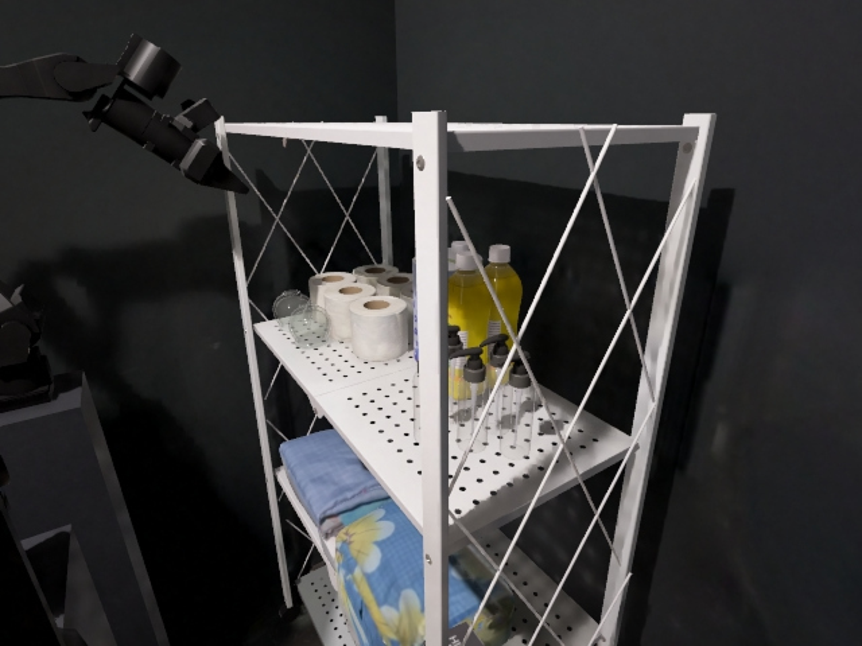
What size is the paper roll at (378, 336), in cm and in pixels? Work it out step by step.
Actual size ≈ 12.6 cm
Opposite edges: (378, 296), (378, 362)
Size in pixels = 362 - 296 = 66 px
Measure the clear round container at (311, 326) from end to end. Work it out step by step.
Actual size ≈ 8.5 cm
Opposite edges: (309, 303), (309, 348)
Size in pixels = 348 - 303 = 45 px
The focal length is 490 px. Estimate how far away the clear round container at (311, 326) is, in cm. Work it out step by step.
Depth = focal length · actual size / size in pixels = 490 · 8.5 / 45 = 92.6 cm
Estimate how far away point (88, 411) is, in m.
0.79
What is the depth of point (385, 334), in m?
0.84
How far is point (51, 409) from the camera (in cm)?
72.5
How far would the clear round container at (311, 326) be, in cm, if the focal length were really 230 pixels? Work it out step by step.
Depth = focal length · actual size / size in pixels = 230 · 8.5 / 45 = 43.4 cm
